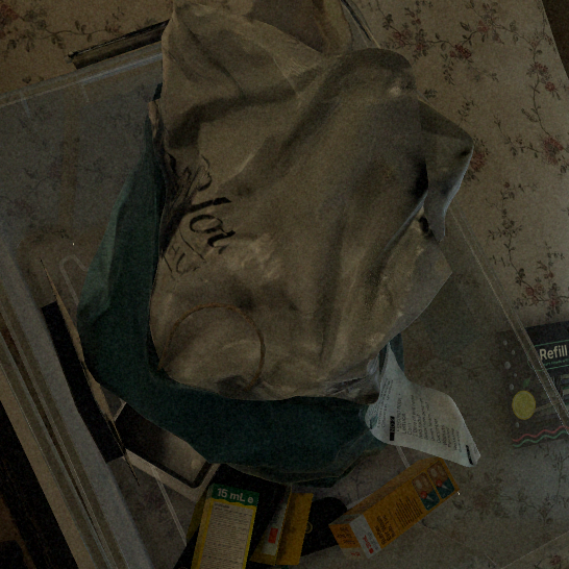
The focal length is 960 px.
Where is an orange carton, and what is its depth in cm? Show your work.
Position in the image: (419, 497)
Opposite edges: (340, 548), (448, 469)
Size in pixels = sqrt((448 - 340)**2 + (548 - 469)**2) = 134 px
True size ~ 14.0 cm
Depth = focal length * true size / size in pixels = 960 * 14.0 / 134 = 100.3 cm
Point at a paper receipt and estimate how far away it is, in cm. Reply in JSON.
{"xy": [417, 417], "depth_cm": 85.4}
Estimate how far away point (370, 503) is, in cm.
97.4
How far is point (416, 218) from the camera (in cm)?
70.7
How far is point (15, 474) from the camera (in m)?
0.837
